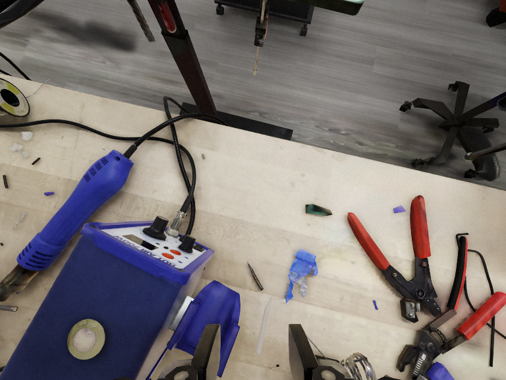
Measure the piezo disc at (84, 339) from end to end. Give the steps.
True span ≈ 2.7 cm
Endpoints: (67, 339), (104, 339)
Span in the image = 104 - 67 = 37 px
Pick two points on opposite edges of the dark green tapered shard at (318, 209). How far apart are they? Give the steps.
True span ≈ 3.8 cm
Endpoints: (305, 208), (330, 211)
Span in the image = √((330 - 305)² + (211 - 208)²) = 25 px
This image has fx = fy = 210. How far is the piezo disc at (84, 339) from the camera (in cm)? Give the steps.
Distance = focal length × true span / span in the image = 210 × 2.7 / 37 = 15.3 cm
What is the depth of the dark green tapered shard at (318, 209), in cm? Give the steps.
Distance = focal length × true span / span in the image = 210 × 3.8 / 25 = 31.9 cm
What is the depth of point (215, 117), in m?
0.36
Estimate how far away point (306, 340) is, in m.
0.10
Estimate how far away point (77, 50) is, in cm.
136.4
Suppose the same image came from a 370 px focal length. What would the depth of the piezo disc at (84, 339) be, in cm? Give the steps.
Distance = focal length × true span / span in the image = 370 × 2.7 / 37 = 27.0 cm
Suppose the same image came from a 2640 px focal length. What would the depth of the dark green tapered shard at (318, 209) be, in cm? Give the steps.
Distance = focal length × true span / span in the image = 2640 × 3.8 / 25 = 401.3 cm
